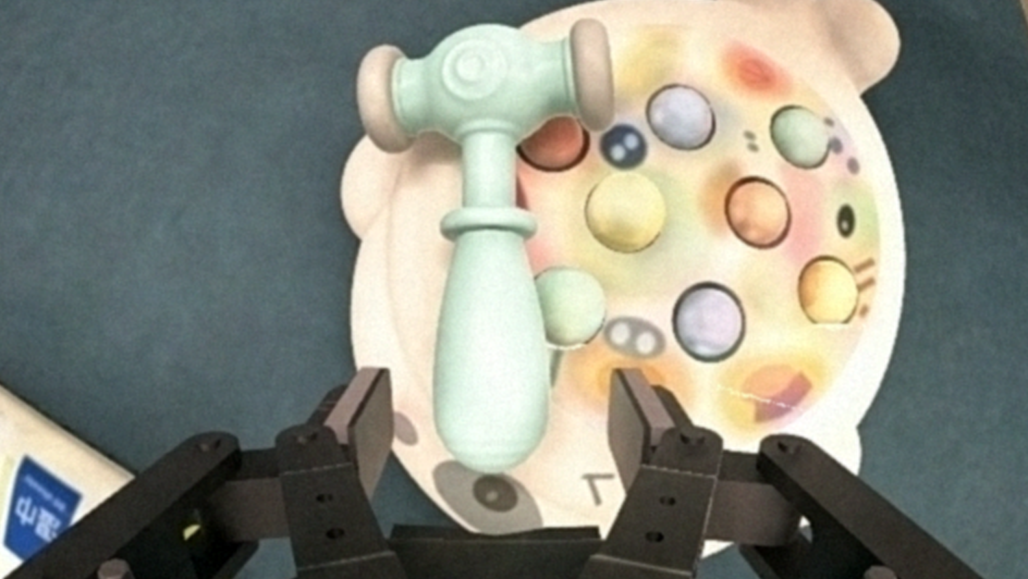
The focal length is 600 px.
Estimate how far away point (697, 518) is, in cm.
7.3
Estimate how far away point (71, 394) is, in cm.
21.8
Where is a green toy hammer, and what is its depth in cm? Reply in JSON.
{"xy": [494, 76], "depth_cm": 15.1}
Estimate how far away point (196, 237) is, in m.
0.232
